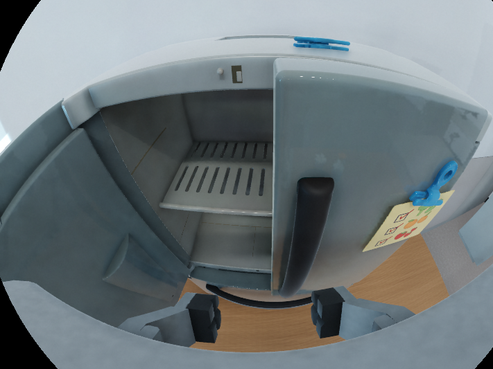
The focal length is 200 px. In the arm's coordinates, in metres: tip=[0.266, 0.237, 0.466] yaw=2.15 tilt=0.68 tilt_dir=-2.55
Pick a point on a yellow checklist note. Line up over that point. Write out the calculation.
Yellow checklist note: at (405, 223)
Where the gripper would land: (267, 328)
Error right in the image ≈ 0.132 m
Error up in the image ≈ 0.054 m
Image right, in the arm's axes = (cos(yaw), sin(yaw)) = (cos(2.15), sin(2.15)) = (-0.547, 0.837)
Image up, in the arm's axes = (-sin(yaw), cos(yaw)) = (-0.837, -0.547)
Move = error right × image right + error up × image up = 0.132 × (-0.547, 0.837) + 0.054 × (-0.837, -0.547) = (-0.117, 0.081) m
Target = tip + move = (0.266, 0.237) + (-0.117, 0.081) = (0.149, 0.318) m
Length of the move = √((-0.117)² + 0.081²) = 0.142 m
Lined up already (within 0.02 m)? 0.142 ≥ 0.02, so no
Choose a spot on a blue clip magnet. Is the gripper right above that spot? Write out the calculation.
Blue clip magnet: at (318, 40)
Where the gripper would land: (267, 328)
Error right in the image ≈ 0.048 m
Error up in the image ≈ 0.147 m
Image right, in the arm's axes = (cos(yaw), sin(yaw)) = (cos(2.15), sin(2.15)) = (-0.547, 0.837)
Image up, in the arm's axes = (-sin(yaw), cos(yaw)) = (-0.837, -0.547)
Move = error right × image right + error up × image up = 0.048 × (-0.547, 0.837) + 0.147 × (-0.837, -0.547) = (-0.149, -0.040) m
Target = tip + move = (0.266, 0.237) + (-0.149, -0.040) = (0.117, 0.197) m
Length of the move = √((-0.149)² + (-0.040)²) = 0.154 m
Lined up (within 0.02 m)? 0.154 ≥ 0.02, so no
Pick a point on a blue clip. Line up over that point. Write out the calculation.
Blue clip: at (438, 183)
Where the gripper would land: (267, 328)
Error right in the image ≈ 0.136 m
Error up in the image ≈ 0.056 m
Image right, in the arm's axes = (cos(yaw), sin(yaw)) = (cos(2.15), sin(2.15)) = (-0.547, 0.837)
Image up, in the arm's axes = (-sin(yaw), cos(yaw)) = (-0.837, -0.547)
Move = error right × image right + error up × image up = 0.136 × (-0.547, 0.837) + 0.056 × (-0.837, -0.547) = (-0.121, 0.083) m
Target = tip + move = (0.266, 0.237) + (-0.121, 0.083) = (0.145, 0.320) m
Length of the move = √((-0.121)² + 0.083²) = 0.147 m
Lined up already (within 0.02 m)? 0.147 ≥ 0.02, so no
